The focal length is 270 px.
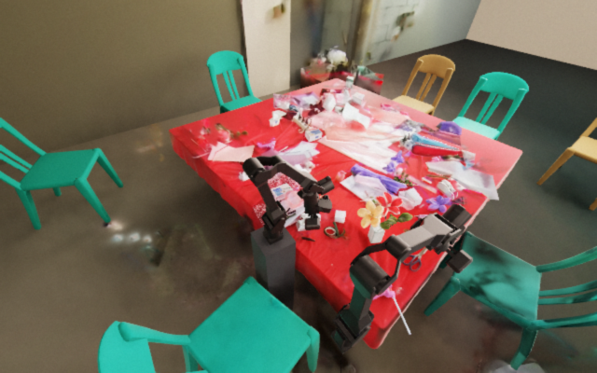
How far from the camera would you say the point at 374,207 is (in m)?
1.11

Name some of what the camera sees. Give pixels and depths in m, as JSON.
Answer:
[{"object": "pink paper", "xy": [227, 154], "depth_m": 1.749}, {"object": "purple paper", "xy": [396, 186], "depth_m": 1.500}]

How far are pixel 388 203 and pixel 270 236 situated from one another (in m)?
0.53

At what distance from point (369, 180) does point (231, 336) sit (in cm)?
101.9

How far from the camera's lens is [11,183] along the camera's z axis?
1.62 meters

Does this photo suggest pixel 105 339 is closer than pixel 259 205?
Yes

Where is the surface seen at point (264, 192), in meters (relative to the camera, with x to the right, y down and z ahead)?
(-0.114, 0.020, 0.911)

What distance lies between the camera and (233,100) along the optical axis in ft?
8.64

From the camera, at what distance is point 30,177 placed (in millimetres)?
1711

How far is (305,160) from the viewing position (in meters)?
1.69

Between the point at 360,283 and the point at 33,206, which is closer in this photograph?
the point at 360,283

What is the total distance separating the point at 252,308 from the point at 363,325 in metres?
0.55

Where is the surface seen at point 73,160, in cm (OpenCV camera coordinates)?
(-153.3, -17.5, 185.1)

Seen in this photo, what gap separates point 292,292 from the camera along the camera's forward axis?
1.39 meters

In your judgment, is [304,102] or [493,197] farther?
[304,102]

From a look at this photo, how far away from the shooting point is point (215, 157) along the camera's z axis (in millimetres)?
1722

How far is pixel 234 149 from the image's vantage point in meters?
1.79

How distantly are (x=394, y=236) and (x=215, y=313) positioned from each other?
839 millimetres
